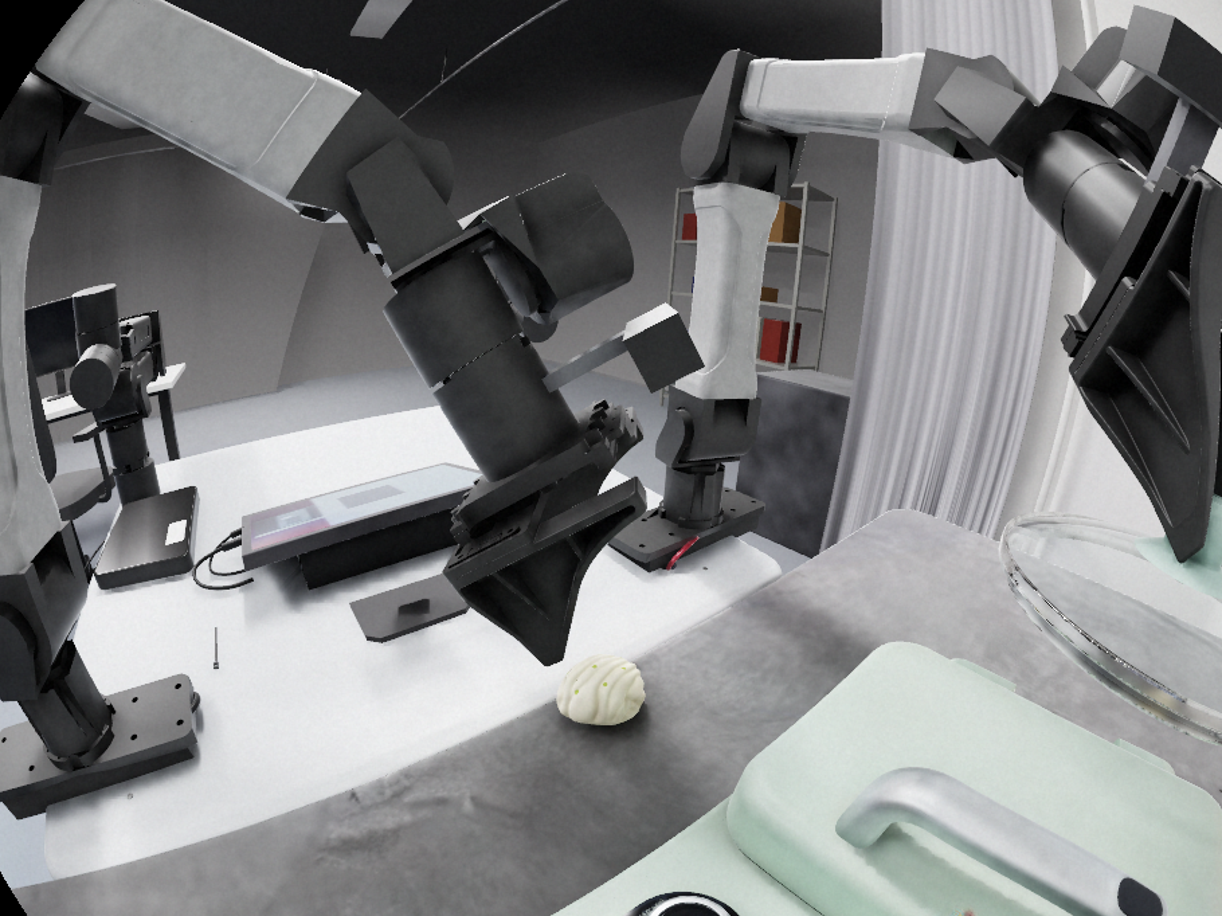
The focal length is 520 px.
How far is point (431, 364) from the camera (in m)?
0.22
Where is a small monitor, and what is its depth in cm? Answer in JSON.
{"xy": [340, 521], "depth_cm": 40.7}
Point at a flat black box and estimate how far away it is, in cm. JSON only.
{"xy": [134, 547], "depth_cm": 35.4}
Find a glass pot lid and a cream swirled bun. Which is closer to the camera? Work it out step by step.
Glass pot lid: at (1103, 598), depth ≈ 11.4 cm
Cream swirled bun: at (613, 680), depth ≈ 31.4 cm
Depths: 11.4 < 31.4
Answer: glass pot lid
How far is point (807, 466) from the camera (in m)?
2.05
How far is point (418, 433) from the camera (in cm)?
77.3
